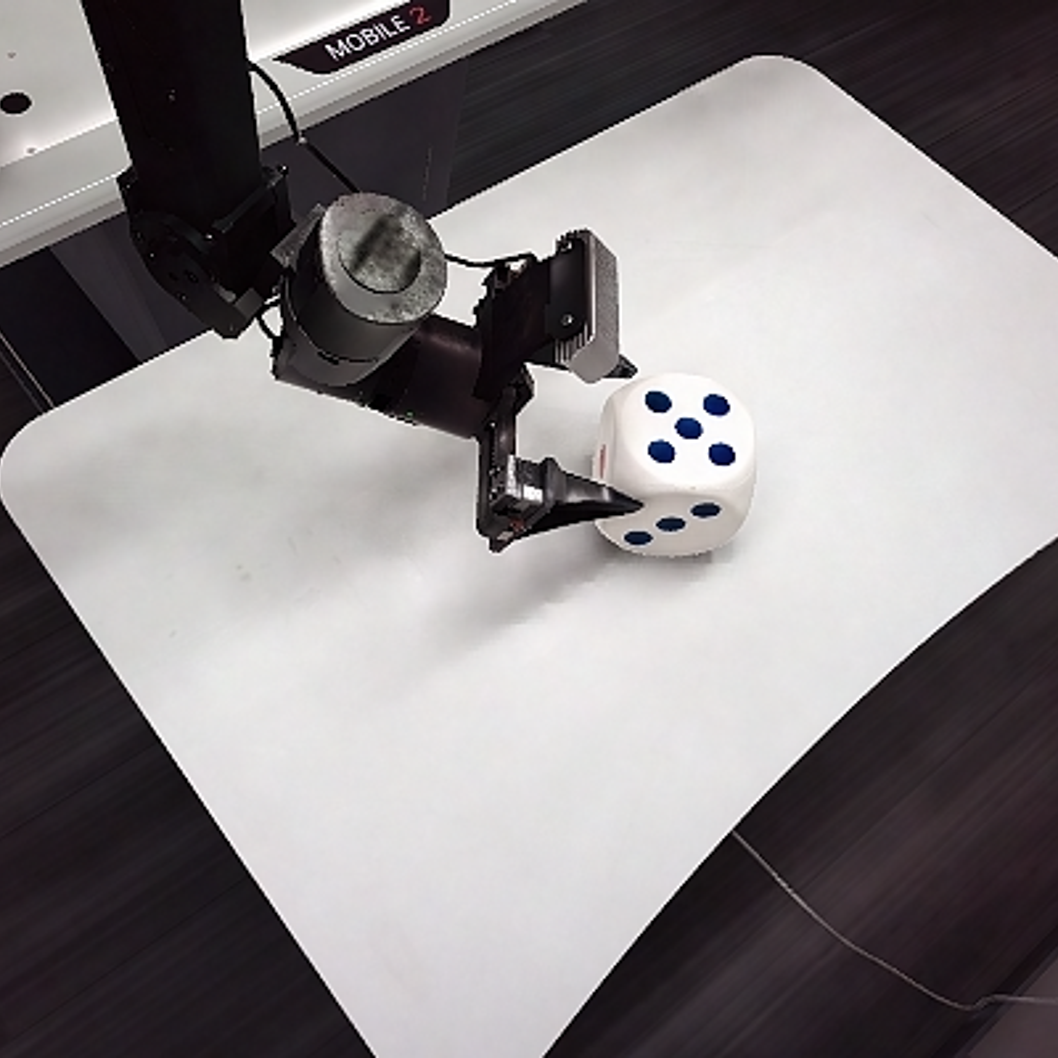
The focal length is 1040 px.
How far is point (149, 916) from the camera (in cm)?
111.6
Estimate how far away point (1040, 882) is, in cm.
123.0
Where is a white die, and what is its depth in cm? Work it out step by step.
Location: (681, 443)
Edges: (674, 373), (674, 554)
Apparent span = 554 − 373 = 181 px
Physical span ≈ 10.7 cm
Distance from the camera = focal length × physical span / apparent span = 1040 × 10.7 / 181 = 61.5 cm
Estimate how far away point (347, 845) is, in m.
0.531
